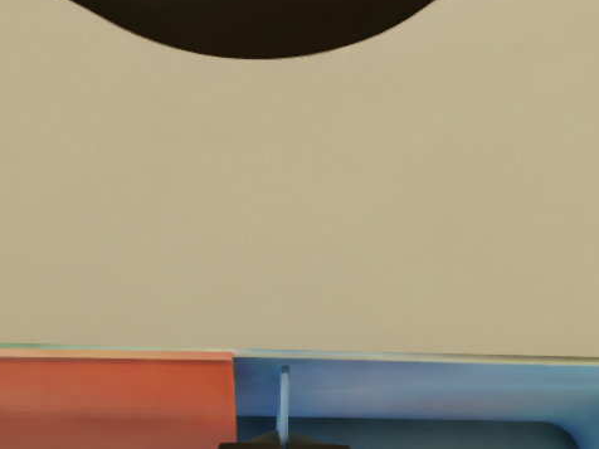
At what distance from the camera does the point at (45, 346) appear, in cm? Digits only.
20.7
Is the point at (258, 128) further away from the camera than the point at (297, 423)? Answer yes or no.
yes
Where along the depth axis is the point at (145, 366), counting from the camera, in cm? Digits only.
20.7
is the camera less than 20 cm away from the point at (112, 211)
Answer yes or no.
no
Distance of the point at (258, 254) from camera < 10 cm? Answer yes or no.
no
